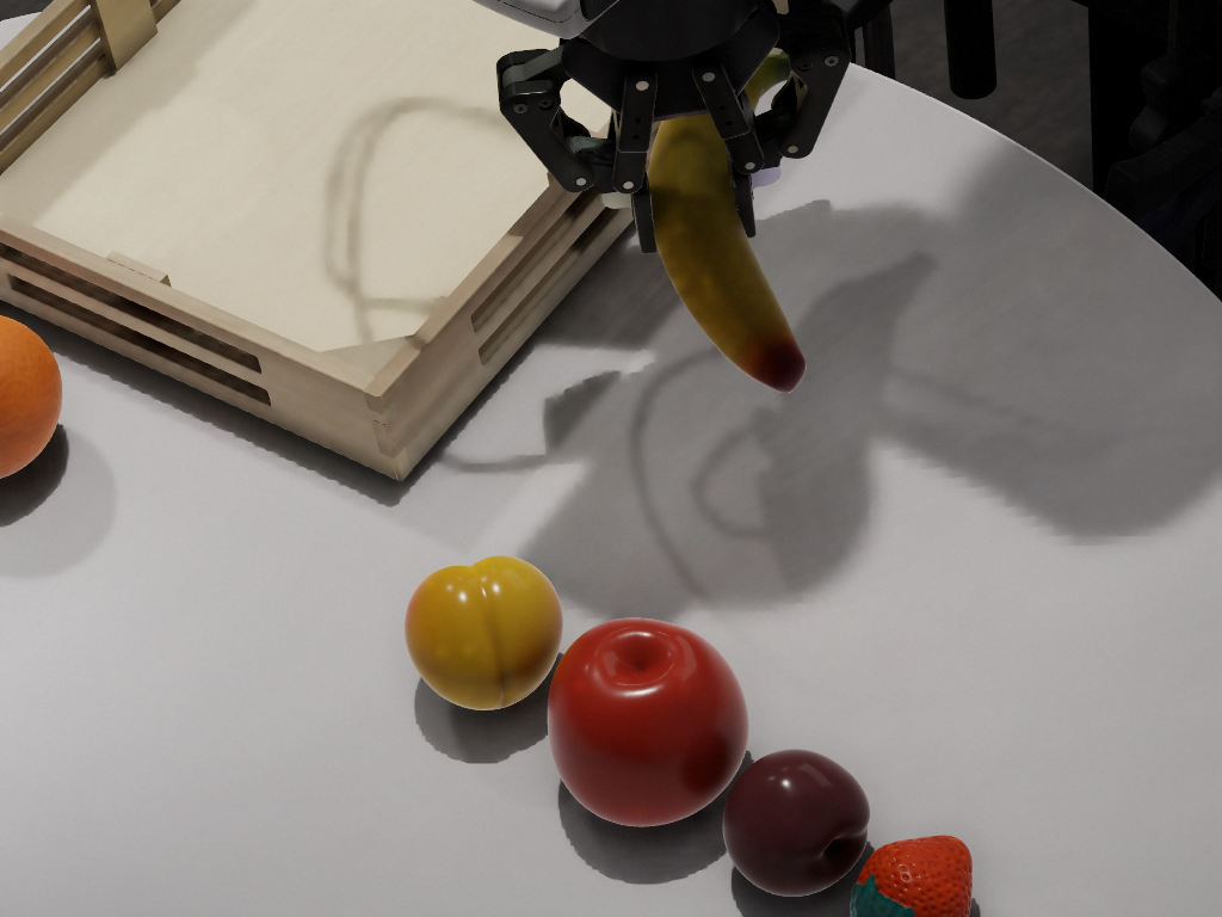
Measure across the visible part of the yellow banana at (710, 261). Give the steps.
Actual size ≈ 3.5 cm
Endpoints: (669, 277), (751, 247)
Size in the image = √((751 - 669)² + (277 - 247)²) = 87 px
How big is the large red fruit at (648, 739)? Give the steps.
Actual size ≈ 7.6 cm
Endpoints: (648, 618), (648, 825)
Size in the image = 825 - 618 = 207 px
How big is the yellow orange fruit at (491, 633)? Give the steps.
Actual size ≈ 6.0 cm
Endpoints: (409, 653), (563, 616)
Size in the image = √((563 - 409)² + (653 - 616)²) = 158 px
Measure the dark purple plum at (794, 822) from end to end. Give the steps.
Actual size ≈ 5.3 cm
Endpoints: (742, 875), (847, 770)
Size in the image = √((847 - 742)² + (875 - 770)²) = 148 px
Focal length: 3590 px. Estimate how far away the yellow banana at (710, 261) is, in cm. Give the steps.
Distance = focal length × actual size / size in the image = 3590 × 3.5 / 87 = 144.4 cm
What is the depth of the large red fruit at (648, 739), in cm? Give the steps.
Distance = focal length × actual size / size in the image = 3590 × 7.6 / 207 = 131.8 cm
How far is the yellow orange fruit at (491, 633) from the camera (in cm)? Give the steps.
Distance = focal length × actual size / size in the image = 3590 × 6.0 / 158 = 136.3 cm
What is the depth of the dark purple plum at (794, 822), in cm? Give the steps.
Distance = focal length × actual size / size in the image = 3590 × 5.3 / 148 = 128.6 cm
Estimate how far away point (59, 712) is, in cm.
142.0
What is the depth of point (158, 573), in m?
1.461
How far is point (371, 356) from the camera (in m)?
1.453
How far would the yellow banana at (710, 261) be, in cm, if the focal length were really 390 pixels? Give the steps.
Distance = focal length × actual size / size in the image = 390 × 3.5 / 87 = 15.7 cm
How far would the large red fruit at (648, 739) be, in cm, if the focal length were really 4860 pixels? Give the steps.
Distance = focal length × actual size / size in the image = 4860 × 7.6 / 207 = 178.4 cm
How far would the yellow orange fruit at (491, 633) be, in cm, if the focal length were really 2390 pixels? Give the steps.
Distance = focal length × actual size / size in the image = 2390 × 6.0 / 158 = 90.8 cm
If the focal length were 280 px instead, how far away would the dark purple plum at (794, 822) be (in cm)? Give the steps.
Distance = focal length × actual size / size in the image = 280 × 5.3 / 148 = 10.0 cm
